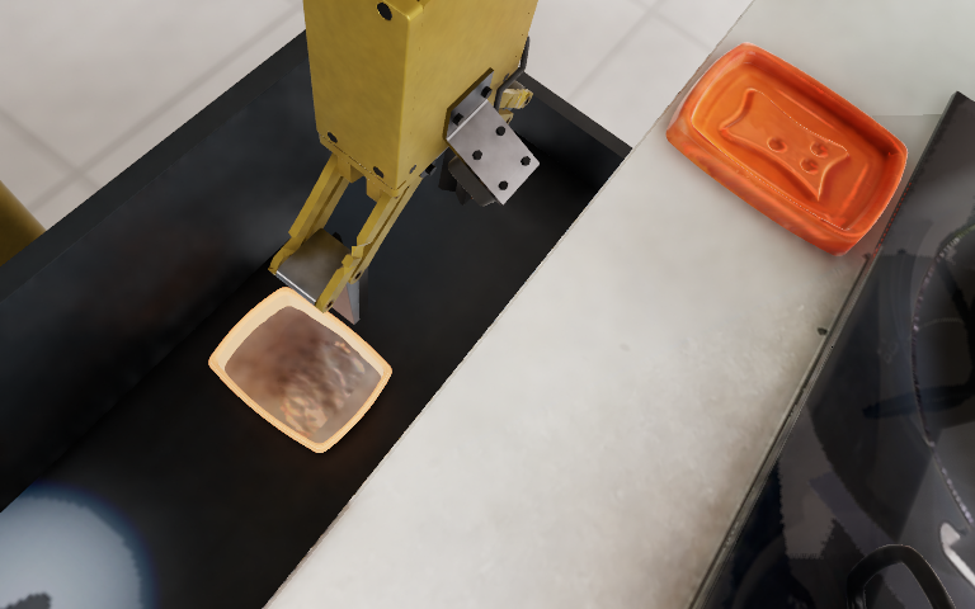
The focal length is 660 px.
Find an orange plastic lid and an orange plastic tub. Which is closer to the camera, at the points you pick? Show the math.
Orange plastic lid: at (833, 168), depth ≈ 32.7 cm
Orange plastic tub: at (296, 345), depth ≈ 46.8 cm
Compare the depths: 32.7 < 46.8
Closer to the camera: orange plastic lid
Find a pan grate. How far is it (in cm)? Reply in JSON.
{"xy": [940, 602], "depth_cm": 19.1}
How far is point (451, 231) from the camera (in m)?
0.541
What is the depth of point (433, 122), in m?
0.238
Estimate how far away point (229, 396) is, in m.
0.461
